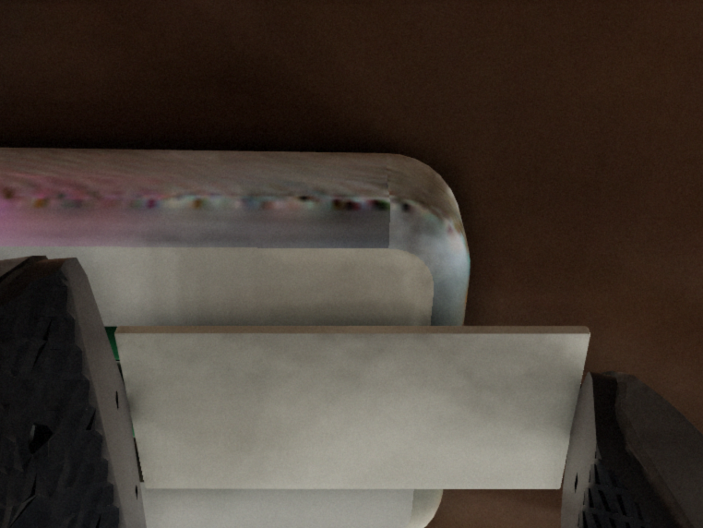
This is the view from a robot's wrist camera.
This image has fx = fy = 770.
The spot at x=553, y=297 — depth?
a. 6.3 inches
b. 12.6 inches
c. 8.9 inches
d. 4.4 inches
d
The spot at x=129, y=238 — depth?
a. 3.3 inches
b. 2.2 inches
a
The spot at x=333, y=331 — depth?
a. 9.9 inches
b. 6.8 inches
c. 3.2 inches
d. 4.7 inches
c
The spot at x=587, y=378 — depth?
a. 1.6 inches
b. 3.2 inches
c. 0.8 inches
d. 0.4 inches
b
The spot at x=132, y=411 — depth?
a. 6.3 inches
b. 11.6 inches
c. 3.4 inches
c
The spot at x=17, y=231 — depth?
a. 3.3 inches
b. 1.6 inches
a
